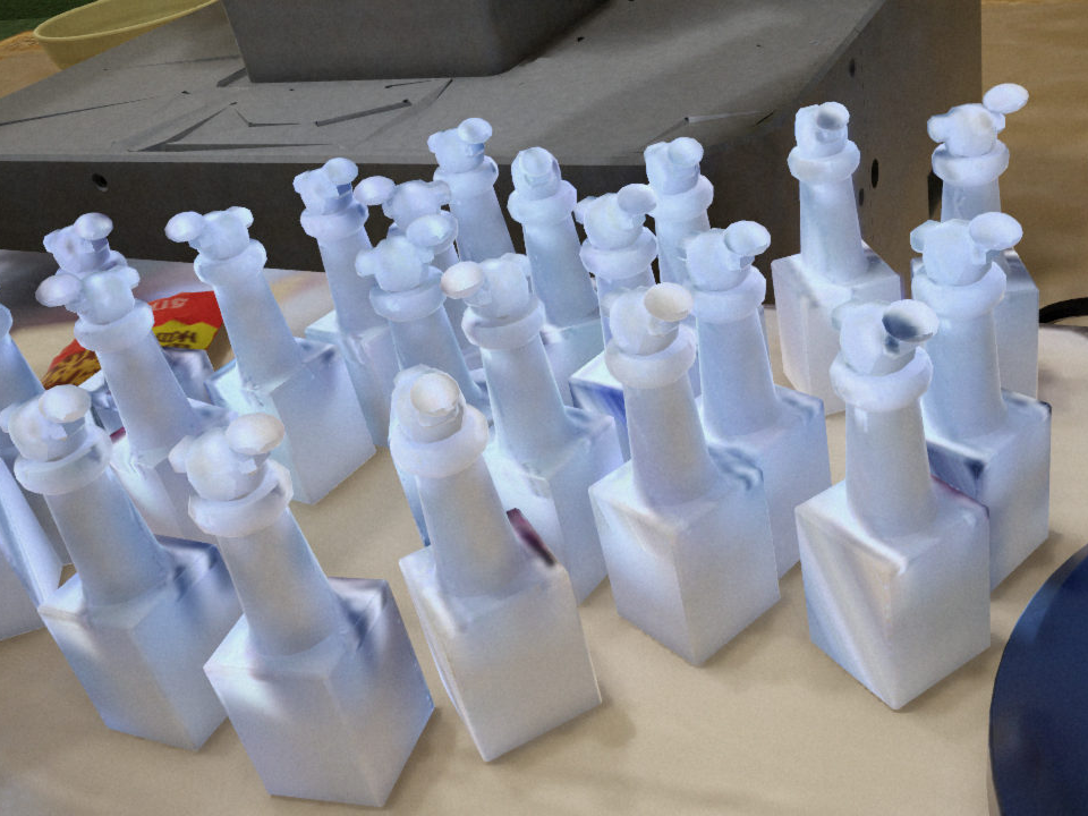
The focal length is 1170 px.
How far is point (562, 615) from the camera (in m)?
0.204
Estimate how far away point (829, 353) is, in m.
0.277
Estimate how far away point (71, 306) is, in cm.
24.1
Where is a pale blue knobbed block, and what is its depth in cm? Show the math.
Position in the image: (326, 424)
Endpoints: (173, 217), (343, 479)
Span in the image = √((343 − 173)² + (479 − 217)²) = 312 px
Actual span ≈ 7.6 cm
Distance = focal length × actual span / span in the image = 1170 × 7.6 / 312 = 28.5 cm
